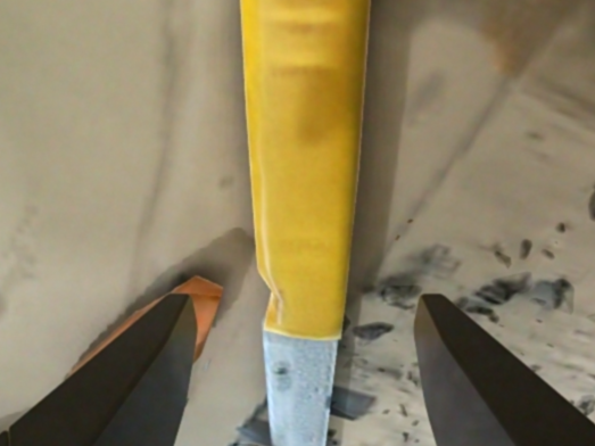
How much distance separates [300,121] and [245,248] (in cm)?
4.5

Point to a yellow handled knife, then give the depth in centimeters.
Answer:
(308, 253), 11.4 centimeters

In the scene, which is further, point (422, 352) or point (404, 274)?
point (404, 274)

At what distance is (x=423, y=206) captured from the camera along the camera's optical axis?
122 mm

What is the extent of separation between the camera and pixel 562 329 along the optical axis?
145mm

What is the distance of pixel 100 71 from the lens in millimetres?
105

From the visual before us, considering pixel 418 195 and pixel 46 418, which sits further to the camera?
pixel 418 195

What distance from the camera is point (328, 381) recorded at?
5.85 inches

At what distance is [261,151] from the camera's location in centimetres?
10.1

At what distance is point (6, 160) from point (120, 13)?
0.047m

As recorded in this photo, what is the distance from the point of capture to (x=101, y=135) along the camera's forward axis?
0.372 ft

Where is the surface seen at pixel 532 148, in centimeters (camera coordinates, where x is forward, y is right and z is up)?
(11.3, 5.4, 1.7)

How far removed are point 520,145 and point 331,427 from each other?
0.375 ft

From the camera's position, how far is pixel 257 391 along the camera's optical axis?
16.3 cm

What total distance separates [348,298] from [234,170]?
50mm

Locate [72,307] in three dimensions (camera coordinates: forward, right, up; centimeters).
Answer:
(14.3, -6.4, -2.4)

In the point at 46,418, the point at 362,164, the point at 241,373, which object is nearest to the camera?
the point at 46,418

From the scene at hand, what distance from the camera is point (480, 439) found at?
6.3 cm
